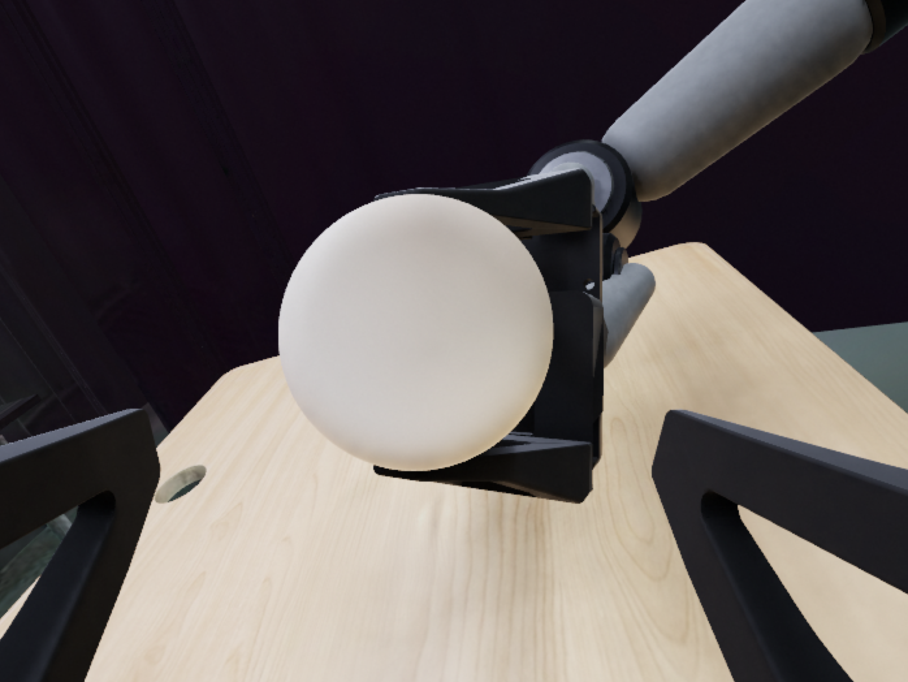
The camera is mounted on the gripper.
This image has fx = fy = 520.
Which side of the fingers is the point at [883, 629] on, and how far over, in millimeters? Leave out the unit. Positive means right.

+175

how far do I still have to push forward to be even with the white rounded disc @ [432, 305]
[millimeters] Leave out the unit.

32

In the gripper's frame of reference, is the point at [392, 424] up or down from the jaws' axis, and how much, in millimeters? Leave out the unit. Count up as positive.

-11

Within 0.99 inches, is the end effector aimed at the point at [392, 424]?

Yep.

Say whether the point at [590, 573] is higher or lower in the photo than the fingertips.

Lower.

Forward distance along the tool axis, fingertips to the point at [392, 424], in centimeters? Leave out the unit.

2.0

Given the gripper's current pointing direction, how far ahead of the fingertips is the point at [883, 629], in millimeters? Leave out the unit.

50

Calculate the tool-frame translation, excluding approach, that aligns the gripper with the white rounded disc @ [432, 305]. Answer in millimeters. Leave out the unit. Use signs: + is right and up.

+6, +14

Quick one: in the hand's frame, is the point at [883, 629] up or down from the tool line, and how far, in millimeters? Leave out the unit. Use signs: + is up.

-119

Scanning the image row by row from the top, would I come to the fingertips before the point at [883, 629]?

Yep.

